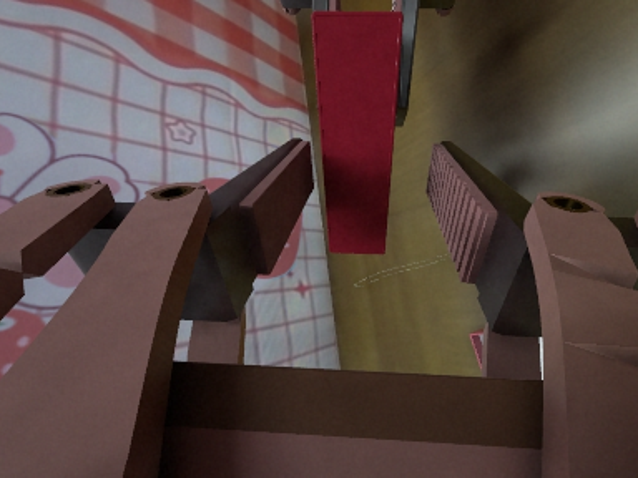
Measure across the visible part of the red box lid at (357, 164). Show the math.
True span ≈ 8.0 cm
Edges: (357, 12), (357, 253)
Span in pixels = 253 - 12 = 241 px
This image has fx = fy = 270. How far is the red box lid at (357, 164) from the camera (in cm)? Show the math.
Depth = focal length × true span / span in pixels = 270 × 8.0 / 241 = 9.0 cm
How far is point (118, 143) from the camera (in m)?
0.257
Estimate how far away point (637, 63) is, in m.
0.160
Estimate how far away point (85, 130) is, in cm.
24.2
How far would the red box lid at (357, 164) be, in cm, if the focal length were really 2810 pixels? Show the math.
Depth = focal length × true span / span in pixels = 2810 × 8.0 / 241 = 93.3 cm
